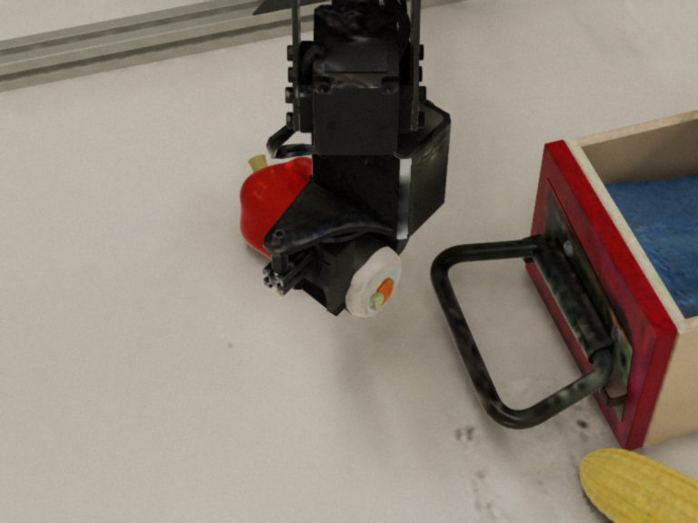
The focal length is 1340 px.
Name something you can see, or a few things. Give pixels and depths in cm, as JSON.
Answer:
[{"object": "drawer", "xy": [603, 322], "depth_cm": 58.9}]

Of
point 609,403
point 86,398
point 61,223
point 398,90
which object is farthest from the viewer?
point 61,223

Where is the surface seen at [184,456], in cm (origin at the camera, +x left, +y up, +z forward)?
(7.4, -8.8, 60.7)

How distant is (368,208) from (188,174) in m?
0.221

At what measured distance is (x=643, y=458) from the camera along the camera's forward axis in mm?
572

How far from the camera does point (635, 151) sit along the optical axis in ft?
2.039

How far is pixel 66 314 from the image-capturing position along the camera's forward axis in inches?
25.90

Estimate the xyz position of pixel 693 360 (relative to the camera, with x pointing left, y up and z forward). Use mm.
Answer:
(-144, -42, 561)

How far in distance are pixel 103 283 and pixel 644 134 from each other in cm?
27.2

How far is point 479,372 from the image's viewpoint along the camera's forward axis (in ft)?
1.906

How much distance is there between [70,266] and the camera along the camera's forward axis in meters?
0.677

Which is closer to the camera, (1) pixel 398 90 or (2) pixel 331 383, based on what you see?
(1) pixel 398 90

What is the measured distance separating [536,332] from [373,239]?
116 millimetres

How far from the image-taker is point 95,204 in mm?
703

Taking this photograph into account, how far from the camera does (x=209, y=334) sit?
2.133 feet

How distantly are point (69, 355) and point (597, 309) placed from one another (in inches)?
9.81

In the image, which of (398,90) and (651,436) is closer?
(398,90)

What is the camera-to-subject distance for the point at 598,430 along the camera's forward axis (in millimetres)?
615
